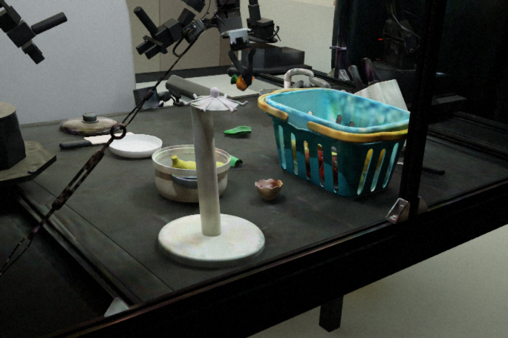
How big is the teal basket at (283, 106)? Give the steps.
Actual size ≈ 22.0 cm
Opposite edges: (272, 123), (398, 160)
Size in pixels = sqrt((398 - 272)^2 + (160 - 123)^2) = 131 px
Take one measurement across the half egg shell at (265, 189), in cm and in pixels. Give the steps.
Actual size ≈ 3.9 cm
Opposite edges: (256, 189), (281, 189)
Size in pixels = 281 - 256 = 25 px
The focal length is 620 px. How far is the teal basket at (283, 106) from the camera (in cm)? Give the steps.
Depth = focal length * actual size / size in pixels = 620 * 22.0 / 131 = 104.1 cm
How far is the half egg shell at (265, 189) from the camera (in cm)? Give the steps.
Depth = focal length * actual size / size in pixels = 620 * 3.9 / 25 = 96.7 cm
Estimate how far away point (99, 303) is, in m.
0.684
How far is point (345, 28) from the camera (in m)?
1.760
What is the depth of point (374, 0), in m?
1.654
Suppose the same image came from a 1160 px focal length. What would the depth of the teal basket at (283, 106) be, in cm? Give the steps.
Depth = focal length * actual size / size in pixels = 1160 * 22.0 / 131 = 194.8 cm
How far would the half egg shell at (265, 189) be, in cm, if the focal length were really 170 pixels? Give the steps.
Depth = focal length * actual size / size in pixels = 170 * 3.9 / 25 = 26.5 cm
